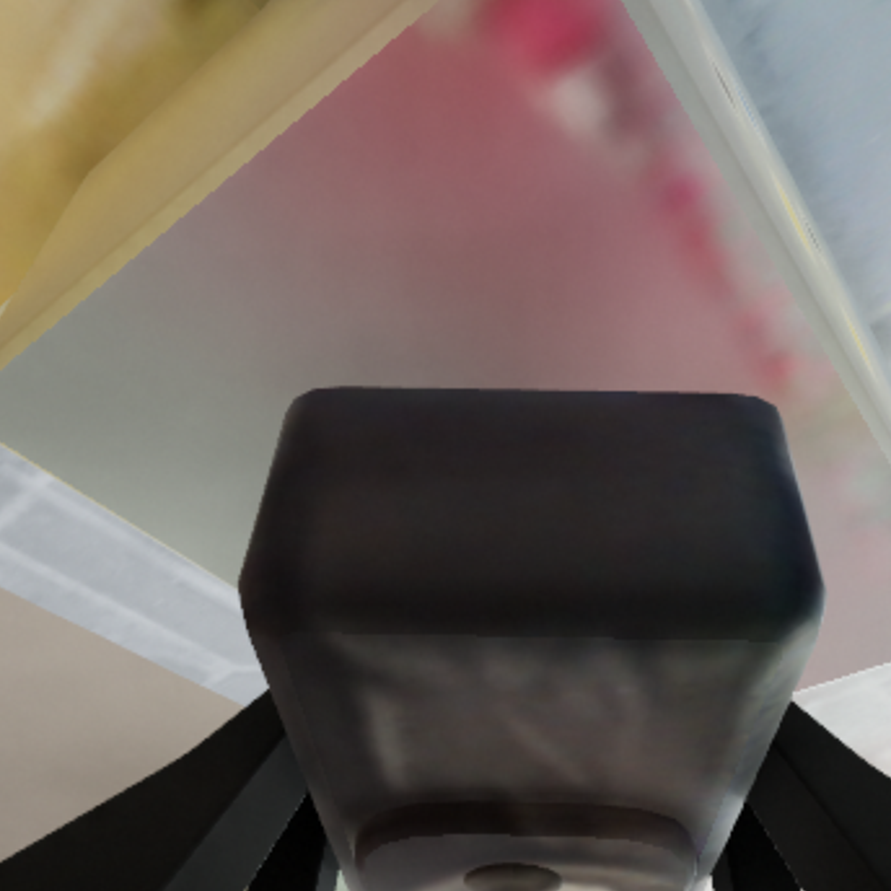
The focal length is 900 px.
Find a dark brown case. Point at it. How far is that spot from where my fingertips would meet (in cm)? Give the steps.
Where the fingertips would meet: pixel (527, 684), depth ~ 11.4 cm
Dark brown case: pixel (622, 635), depth ~ 6.8 cm
Ahead = object depth - fingertip depth = 6.8 - 11.4 = -4.6 cm
Right of the fingertips ~ 0.7 cm
Down from the fingertips ~ -1.1 cm
Total distance = sqrt(ahead**2 + right**2 + down**2) = sqrt((-4.6)**2 + 0.7**2 + (-1.1)**2) = 4.8 cm
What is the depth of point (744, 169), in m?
0.097
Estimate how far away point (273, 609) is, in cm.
6.7
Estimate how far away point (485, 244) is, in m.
0.102
